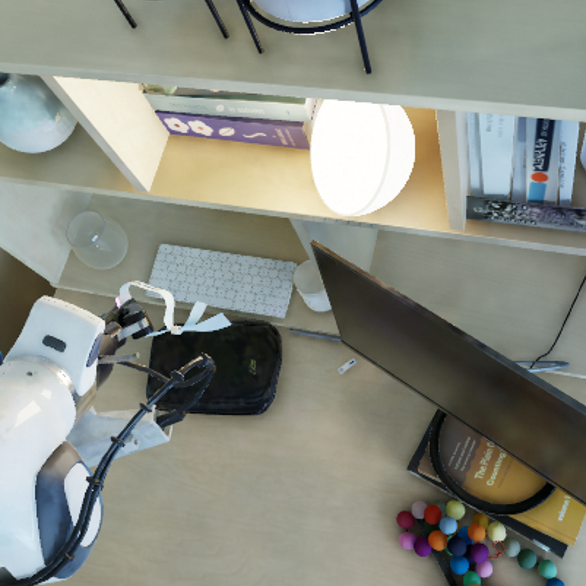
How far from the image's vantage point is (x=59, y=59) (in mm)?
704

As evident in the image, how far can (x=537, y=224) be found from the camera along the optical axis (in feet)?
2.690

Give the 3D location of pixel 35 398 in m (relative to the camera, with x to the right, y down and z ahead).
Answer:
(-0.214, 0.086, 0.653)

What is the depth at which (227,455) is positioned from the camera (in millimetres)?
1324

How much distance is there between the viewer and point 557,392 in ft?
2.509

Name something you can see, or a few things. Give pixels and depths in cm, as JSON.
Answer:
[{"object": "clear glass container", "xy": [110, 243], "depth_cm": 140.4}]

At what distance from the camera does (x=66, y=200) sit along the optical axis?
147.8 centimetres

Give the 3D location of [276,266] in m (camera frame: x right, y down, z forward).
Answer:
(-0.028, -0.050, 1.392)

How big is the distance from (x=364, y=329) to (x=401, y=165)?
31.1 centimetres

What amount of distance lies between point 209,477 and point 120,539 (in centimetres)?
17.8

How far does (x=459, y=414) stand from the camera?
1.061m

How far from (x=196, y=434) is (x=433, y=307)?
0.467 metres

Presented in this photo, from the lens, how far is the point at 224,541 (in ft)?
4.186

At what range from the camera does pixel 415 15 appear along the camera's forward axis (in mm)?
631

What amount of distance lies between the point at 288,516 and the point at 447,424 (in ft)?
0.999
